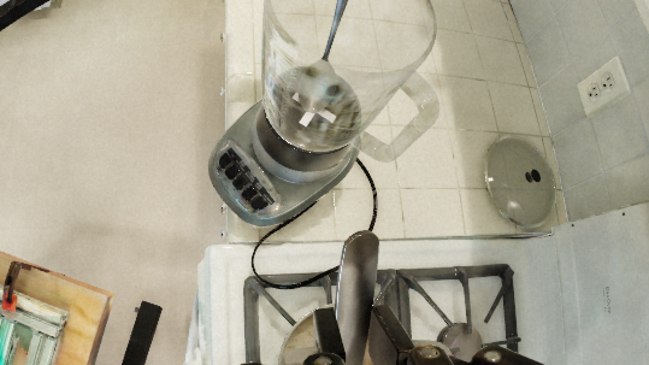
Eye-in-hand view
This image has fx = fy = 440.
Query: Which way is the blender at (229,165) from the hand, and how far along each of the hand's axes? No need to be exact. Write numbers in words.
Result: left: nine centimetres, up: two centimetres, forward: forty-two centimetres
